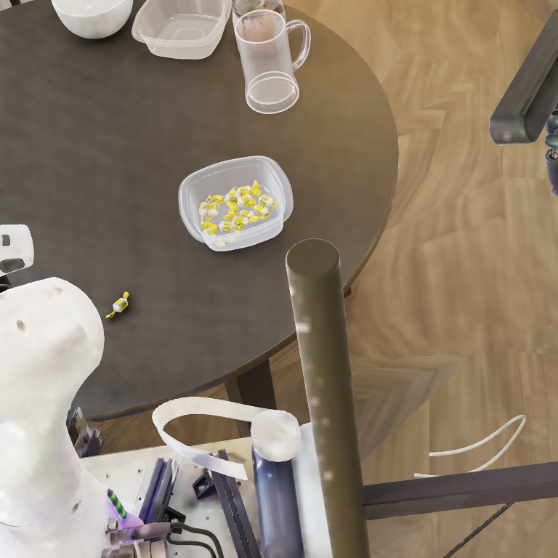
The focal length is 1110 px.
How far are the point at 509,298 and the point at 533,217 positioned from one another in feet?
0.874

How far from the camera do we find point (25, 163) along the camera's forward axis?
1929 mm

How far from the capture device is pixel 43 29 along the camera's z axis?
7.162 ft

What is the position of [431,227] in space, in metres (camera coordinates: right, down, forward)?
(0.376, -0.126, 2.726)

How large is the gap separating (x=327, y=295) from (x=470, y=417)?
69.24 inches

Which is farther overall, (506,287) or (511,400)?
(506,287)

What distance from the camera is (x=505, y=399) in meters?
2.378

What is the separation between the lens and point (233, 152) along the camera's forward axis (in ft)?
6.191

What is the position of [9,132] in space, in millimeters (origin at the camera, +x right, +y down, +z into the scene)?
(-483, -262, 1989)

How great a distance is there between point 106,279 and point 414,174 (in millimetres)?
1312

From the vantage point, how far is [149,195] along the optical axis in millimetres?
1842

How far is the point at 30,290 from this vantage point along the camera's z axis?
1.014 metres

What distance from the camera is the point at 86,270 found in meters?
1.747

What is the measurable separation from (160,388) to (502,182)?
147.7 cm

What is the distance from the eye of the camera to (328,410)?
0.755 metres

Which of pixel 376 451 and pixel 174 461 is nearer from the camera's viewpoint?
pixel 174 461

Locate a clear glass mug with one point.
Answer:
(275, 63)

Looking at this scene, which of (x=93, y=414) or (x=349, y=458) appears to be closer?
(x=349, y=458)
